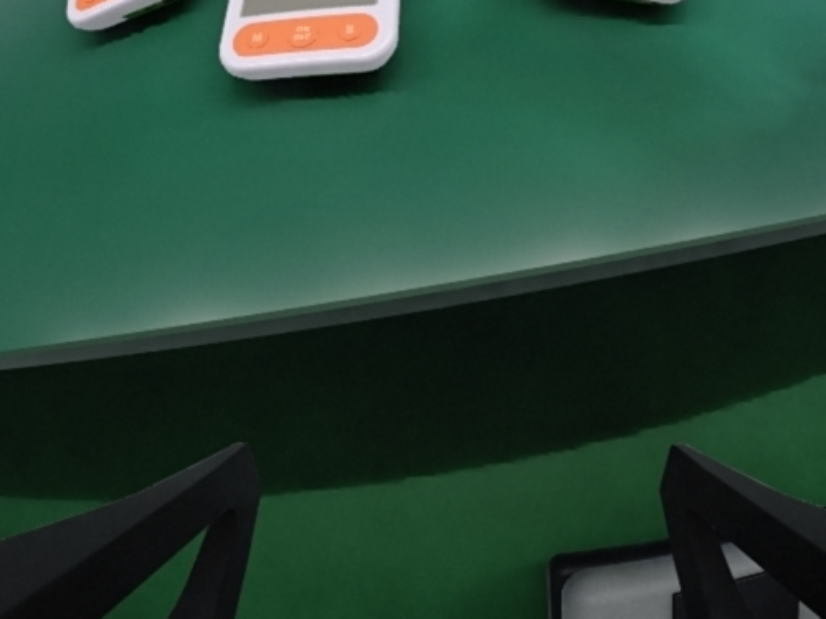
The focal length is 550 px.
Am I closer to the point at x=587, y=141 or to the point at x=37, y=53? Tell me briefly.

Should be the point at x=587, y=141.

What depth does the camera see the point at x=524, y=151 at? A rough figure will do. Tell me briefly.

20 centimeters, roughly.

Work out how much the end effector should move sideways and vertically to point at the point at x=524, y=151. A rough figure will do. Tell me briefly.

About 2 centimeters to the right and 5 centimeters up.

